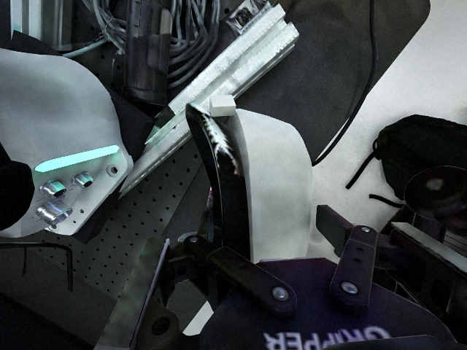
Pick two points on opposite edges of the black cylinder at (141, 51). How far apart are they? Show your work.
Real size: about 5.0 cm
Edge pixels: (124, 50), (169, 53)
Size in pixels = sqrt((169 - 124)^2 + (53 - 50)^2) = 45 px
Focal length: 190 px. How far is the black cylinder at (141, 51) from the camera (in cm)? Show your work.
Depth = focal length * real size / size in pixels = 190 * 5.0 / 45 = 21.1 cm
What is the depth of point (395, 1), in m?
0.213
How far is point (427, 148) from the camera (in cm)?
75.7
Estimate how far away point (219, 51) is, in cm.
23.7
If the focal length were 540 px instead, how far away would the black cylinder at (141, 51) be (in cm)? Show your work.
Depth = focal length * real size / size in pixels = 540 * 5.0 / 45 = 60.0 cm
